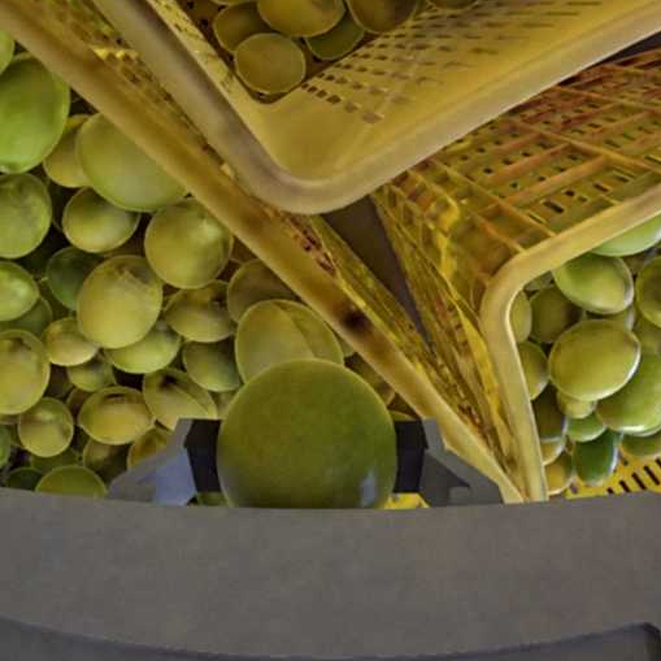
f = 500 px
* **the yellow lemon at [12, 391] camera distance:** 10.9 in
* **the yellow lemon at [12, 391] / the spot at [309, 527] distance:** 10.6 in
* **true distance the spot at [473, 564] to the spot at [13, 595]:** 3.7 in
* **range to the spot at [13, 595]:** 3.0 in
* **the spot at [125, 25] distance to camera:** 5.0 in
* **farther from lens, the spot at [542, 85] or the spot at [327, 590]:** the spot at [542, 85]
